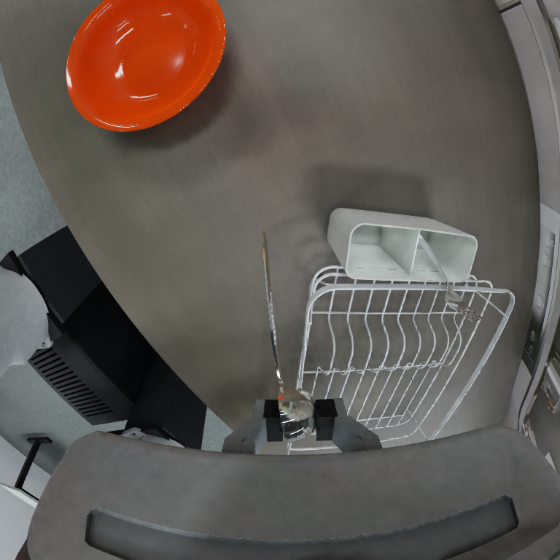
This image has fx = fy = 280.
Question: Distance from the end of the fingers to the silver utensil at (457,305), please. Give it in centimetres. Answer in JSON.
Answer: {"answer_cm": 20.0}

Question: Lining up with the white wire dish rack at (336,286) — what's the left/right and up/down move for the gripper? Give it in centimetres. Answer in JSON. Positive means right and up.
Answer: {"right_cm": 4.1, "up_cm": 3.1}

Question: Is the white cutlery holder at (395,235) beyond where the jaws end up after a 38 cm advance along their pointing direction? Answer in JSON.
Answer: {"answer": false}

